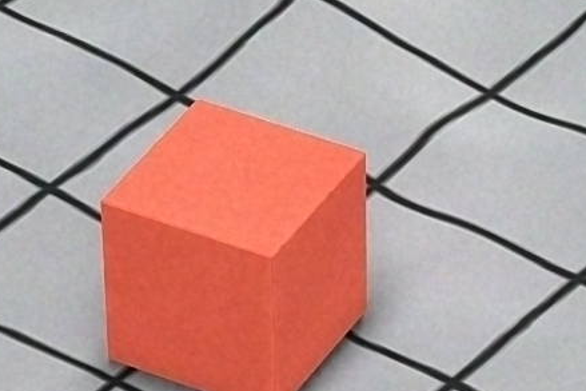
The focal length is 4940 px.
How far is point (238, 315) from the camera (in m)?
0.883
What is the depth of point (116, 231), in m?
0.887
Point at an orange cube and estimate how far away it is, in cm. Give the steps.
Location: (258, 204)
Edge pixels: (191, 386), (275, 122)
Span in the image = sqrt((275 - 191)^2 + (386 - 122)^2) = 277 px
True span: about 5.0 cm
Depth = focal length * true span / span in the image = 4940 * 5.0 / 277 = 89.2 cm
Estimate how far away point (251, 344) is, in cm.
88.6
